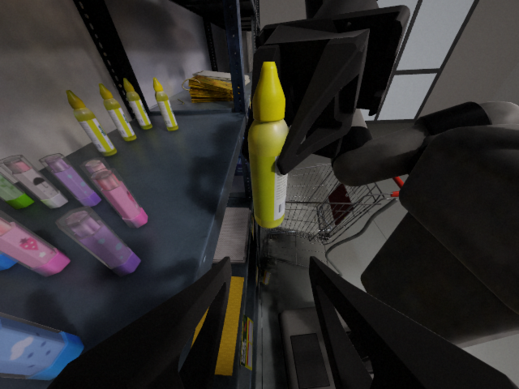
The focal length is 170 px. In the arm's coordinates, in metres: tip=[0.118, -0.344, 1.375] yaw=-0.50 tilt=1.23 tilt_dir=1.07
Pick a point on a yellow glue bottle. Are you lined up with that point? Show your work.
Yellow glue bottle: at (266, 195)
Going straight down, the gripper lands at: (270, 383)
Offset right in the picture ≈ -0.002 m
Offset up in the picture ≈ 0.045 m
Picture right, in the arm's axes = (cos(yaw), sin(yaw)) = (cos(-0.50), sin(-0.50)) = (0.878, -0.479)
Picture up, in the arm's axes = (-sin(yaw), cos(yaw)) = (0.479, 0.878)
Move = offset right × picture right + offset up × picture up = -0.002 × (0.878, -0.479) + 0.045 × (0.479, 0.878) = (0.020, 0.040) m
New position = tip + move = (0.118, -0.344) + (0.020, 0.040) = (0.138, -0.304) m
Distance to move = √(0.020² + 0.040²) = 0.045 m
Lined up (within 0.02 m)? 0.045 ≥ 0.02, so no
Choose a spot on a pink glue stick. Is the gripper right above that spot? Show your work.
Pink glue stick: at (12, 245)
Going straight down, the gripper lands at: (270, 383)
Offset right in the picture ≈ -0.213 m
Offset up in the picture ≈ 0.021 m
Picture right, in the arm's axes = (cos(yaw), sin(yaw)) = (cos(-0.50), sin(-0.50)) = (0.878, -0.479)
Picture up, in the arm's axes = (-sin(yaw), cos(yaw)) = (0.479, 0.878)
Move = offset right × picture right + offset up × picture up = -0.213 × (0.878, -0.479) + 0.021 × (0.479, 0.878) = (-0.177, 0.120) m
New position = tip + move = (0.118, -0.344) + (-0.177, 0.120) = (-0.059, -0.224) m
Distance to move = √((-0.177)² + 0.120²) = 0.214 m
Lined up (within 0.02 m)? 0.214 ≥ 0.02, so no
